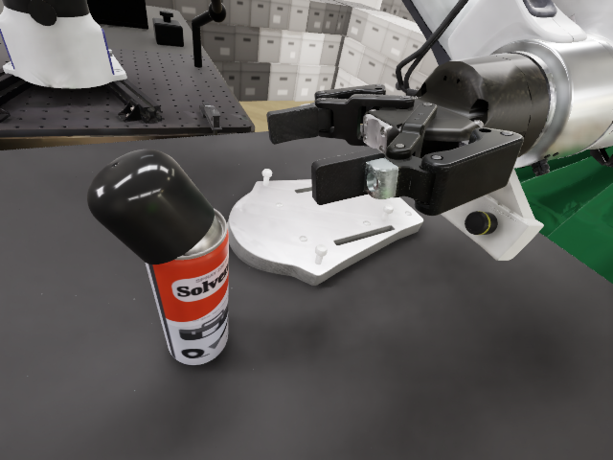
Checking: how far is the black knobbed box near [172, 34] from my camera right now? -> 941 millimeters.
What's the range from the camera to the black can lid near [157, 203]? -> 153 millimeters.
How far is it from the black knobbed box near [172, 34] over to the black can lid near [157, 203]? -> 1042 millimeters.
